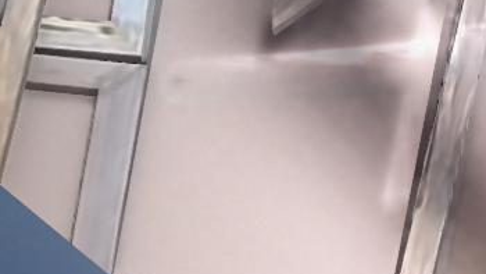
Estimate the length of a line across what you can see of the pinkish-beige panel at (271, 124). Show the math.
Real size ≈ 22.3 cm
Endpoints: (144, 101), (417, 151)
Size in pixels = √((417 − 144)² + (151 − 101)²) = 278 px
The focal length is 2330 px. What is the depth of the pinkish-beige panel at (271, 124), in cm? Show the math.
Depth = focal length × real size / size in pixels = 2330 × 22.3 / 278 = 186.9 cm
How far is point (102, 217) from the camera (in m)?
1.817
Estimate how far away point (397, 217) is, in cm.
184.0
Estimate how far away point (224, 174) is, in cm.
184.9
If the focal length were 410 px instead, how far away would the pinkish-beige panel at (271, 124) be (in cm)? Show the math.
Depth = focal length × real size / size in pixels = 410 × 22.3 / 278 = 32.9 cm
